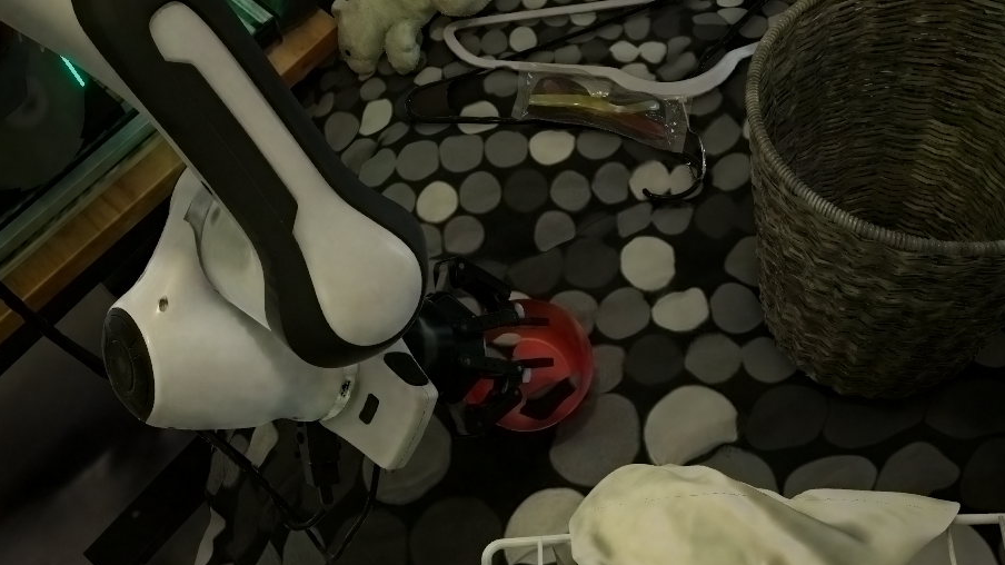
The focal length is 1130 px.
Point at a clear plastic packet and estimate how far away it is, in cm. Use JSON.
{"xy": [579, 99], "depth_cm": 106.9}
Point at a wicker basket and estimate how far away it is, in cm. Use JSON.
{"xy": [831, 276], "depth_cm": 83.5}
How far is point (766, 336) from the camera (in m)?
1.033
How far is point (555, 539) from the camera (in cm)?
61.8
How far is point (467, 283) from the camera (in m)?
0.837
